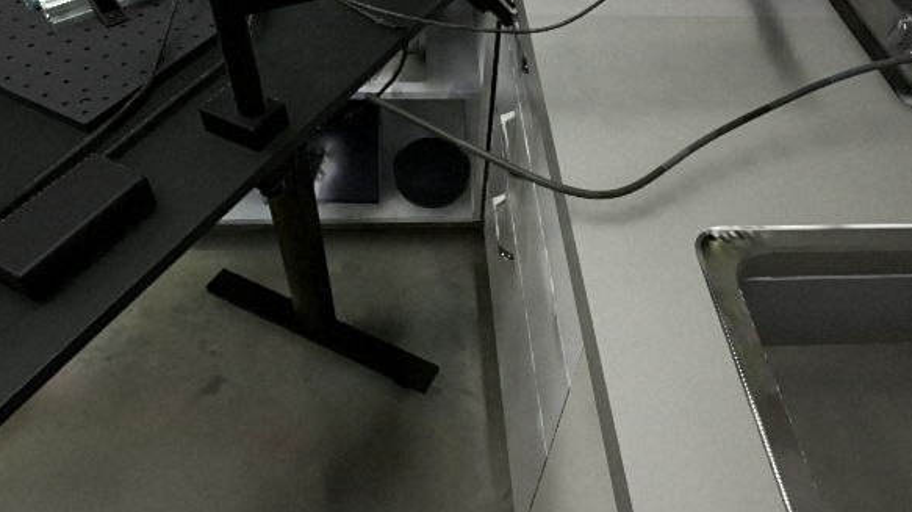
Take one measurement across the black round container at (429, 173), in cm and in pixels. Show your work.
Physical span ≈ 19.8 cm
Opposite edges: (393, 173), (470, 173)
Span in pixels = 470 - 393 = 77 px
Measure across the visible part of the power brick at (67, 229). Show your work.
Physical span ≈ 6.8 cm
Opposite edges: (40, 192), (88, 259)
Span in pixels = √((88 - 40)² + (259 - 192)²) = 82 px
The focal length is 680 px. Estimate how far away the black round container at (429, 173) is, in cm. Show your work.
Distance from the camera = focal length · physical span / span in pixels = 680 · 19.8 / 77 = 174.9 cm
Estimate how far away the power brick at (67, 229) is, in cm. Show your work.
Distance from the camera = focal length · physical span / span in pixels = 680 · 6.8 / 82 = 56.4 cm
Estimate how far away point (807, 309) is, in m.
0.721
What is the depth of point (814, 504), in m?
0.493
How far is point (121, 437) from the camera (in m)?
1.488
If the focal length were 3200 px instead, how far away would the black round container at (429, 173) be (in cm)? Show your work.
Distance from the camera = focal length · physical span / span in pixels = 3200 · 19.8 / 77 = 822.9 cm
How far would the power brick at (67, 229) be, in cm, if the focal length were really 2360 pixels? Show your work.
Distance from the camera = focal length · physical span / span in pixels = 2360 · 6.8 / 82 = 195.7 cm
